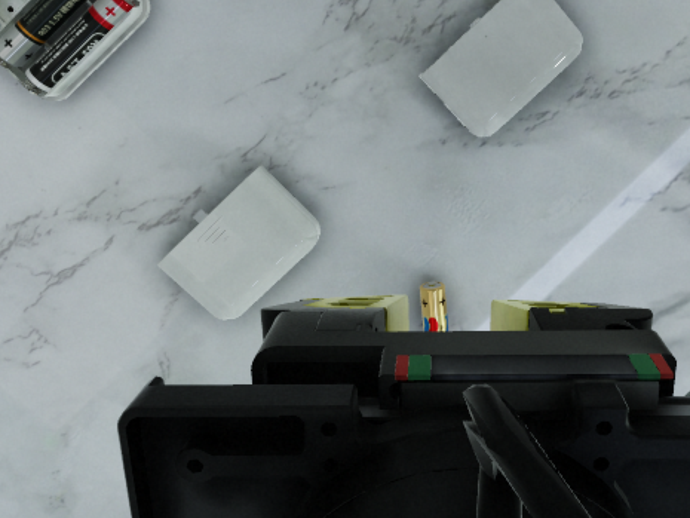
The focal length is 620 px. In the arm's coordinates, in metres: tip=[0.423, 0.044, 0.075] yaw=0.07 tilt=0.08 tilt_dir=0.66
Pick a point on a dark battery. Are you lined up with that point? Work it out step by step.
Dark battery: pixel (73, 42)
Where the gripper would land: (436, 261)
Gap right in the image ≈ -0.125 m
Gap up in the image ≈ 0.084 m
Image right, in the arm's axes = (cos(yaw), sin(yaw)) = (cos(0.07), sin(0.07)) = (0.998, 0.070)
Image up, in the arm's axes = (-sin(yaw), cos(yaw)) = (-0.070, 0.998)
Move = gap right × image right + gap up × image up = -0.125 × (0.998, 0.070) + 0.084 × (-0.070, 0.998) = (-0.131, 0.075) m
New position = tip + move = (0.423, 0.044) + (-0.131, 0.075) = (0.292, 0.119) m
Length of the move = √((-0.131)² + 0.075²) = 0.151 m
Lined up (within 0.02 m)? 0.151 ≥ 0.02, so no
